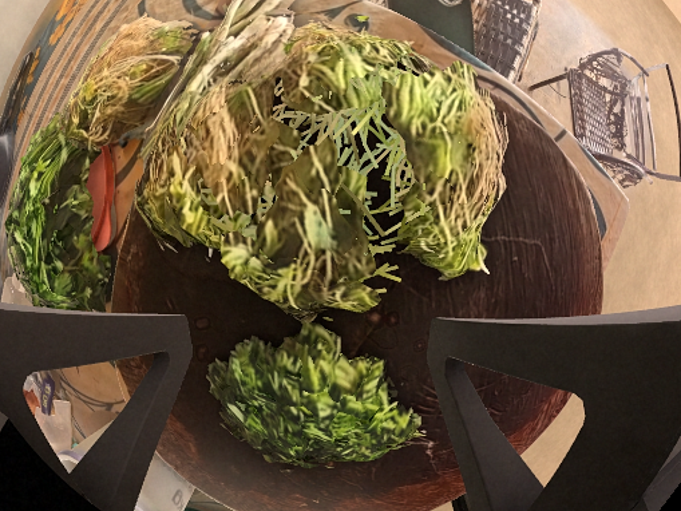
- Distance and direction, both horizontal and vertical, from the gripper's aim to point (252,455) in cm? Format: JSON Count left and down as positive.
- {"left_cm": 5.3, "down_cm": 15.4}
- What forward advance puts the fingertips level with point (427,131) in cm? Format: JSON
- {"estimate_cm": 3.0}
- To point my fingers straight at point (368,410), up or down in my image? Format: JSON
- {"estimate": "down"}
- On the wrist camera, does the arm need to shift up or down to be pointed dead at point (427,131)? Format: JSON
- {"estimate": "up"}
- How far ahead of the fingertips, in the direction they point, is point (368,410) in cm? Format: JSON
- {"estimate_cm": 5.7}
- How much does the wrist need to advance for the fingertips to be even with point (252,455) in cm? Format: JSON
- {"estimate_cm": 7.8}
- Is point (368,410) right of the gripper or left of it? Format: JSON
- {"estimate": "right"}
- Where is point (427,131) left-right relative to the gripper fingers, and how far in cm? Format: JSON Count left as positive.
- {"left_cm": -4.5}
